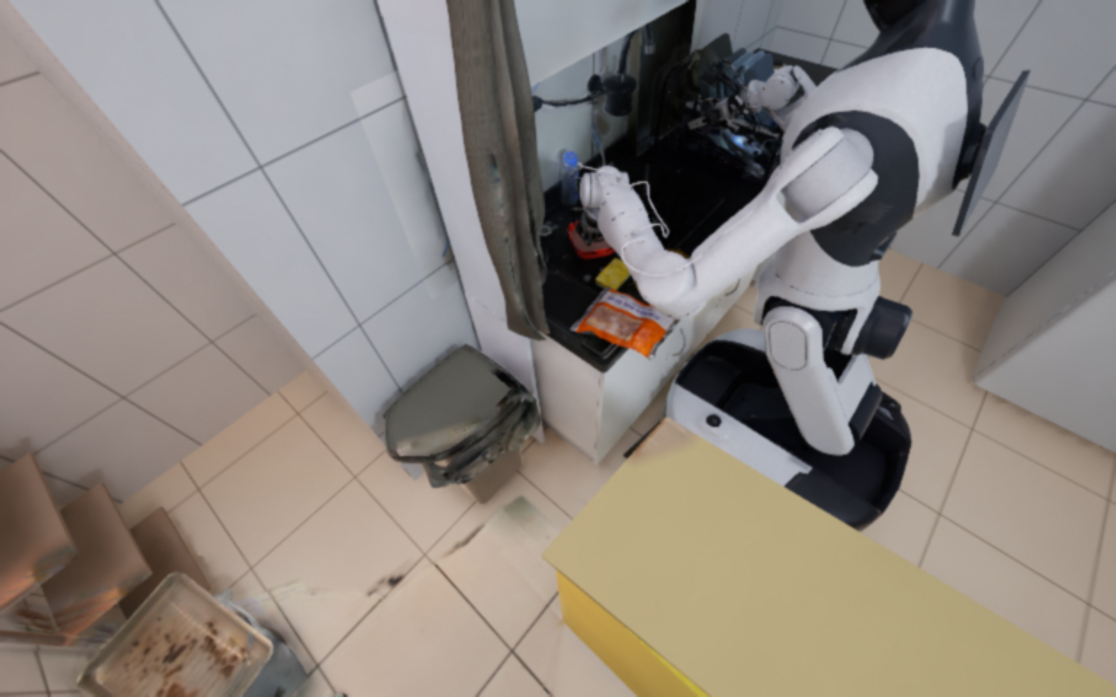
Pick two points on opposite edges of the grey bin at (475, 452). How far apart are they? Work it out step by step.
Real size: about 36.5 cm
Edges: (424, 471), (510, 373)
Size in the image = sqrt((510 - 424)^2 + (471 - 373)^2) = 130 px
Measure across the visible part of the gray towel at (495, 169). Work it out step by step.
Real size: about 13.0 cm
Edges: (469, 173), (538, 164)
Size in the image = sqrt((538 - 469)^2 + (173 - 164)^2) = 70 px
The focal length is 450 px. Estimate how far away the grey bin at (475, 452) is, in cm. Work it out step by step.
Depth = focal length * real size / size in the image = 450 * 36.5 / 130 = 126.3 cm
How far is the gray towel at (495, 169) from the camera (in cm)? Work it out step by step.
Depth = focal length * real size / size in the image = 450 * 13.0 / 70 = 83.6 cm
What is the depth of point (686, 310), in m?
0.83
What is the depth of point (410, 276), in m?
1.18
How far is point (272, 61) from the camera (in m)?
0.72
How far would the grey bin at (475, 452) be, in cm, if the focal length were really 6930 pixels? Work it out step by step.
Depth = focal length * real size / size in the image = 6930 * 36.5 / 130 = 1945.7 cm
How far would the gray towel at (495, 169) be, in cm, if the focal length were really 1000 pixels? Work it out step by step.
Depth = focal length * real size / size in the image = 1000 * 13.0 / 70 = 185.7 cm
